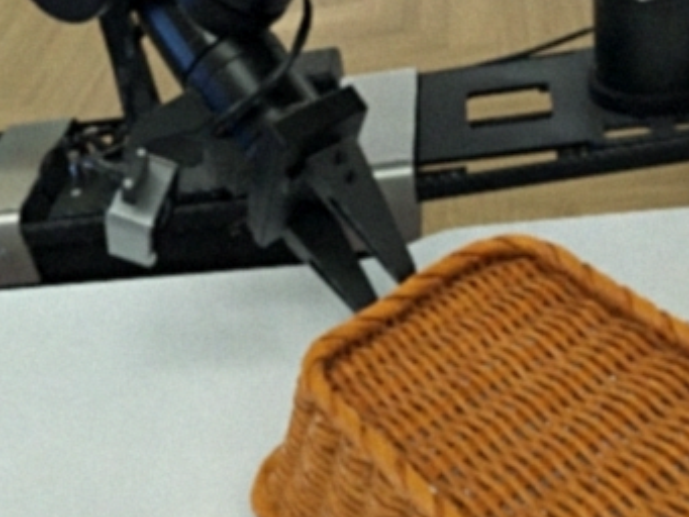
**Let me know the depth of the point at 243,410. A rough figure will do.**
It's roughly 53 centimetres from the lens.

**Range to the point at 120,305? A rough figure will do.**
About 62 centimetres.

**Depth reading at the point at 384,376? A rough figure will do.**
Depth: 41 centimetres.

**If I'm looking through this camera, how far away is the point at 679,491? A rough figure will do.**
It's 35 centimetres away.

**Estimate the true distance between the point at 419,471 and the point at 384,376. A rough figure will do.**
Roughly 5 centimetres in a straight line.

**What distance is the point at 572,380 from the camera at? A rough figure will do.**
Its depth is about 39 centimetres.

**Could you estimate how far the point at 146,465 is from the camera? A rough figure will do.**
Close to 51 centimetres.

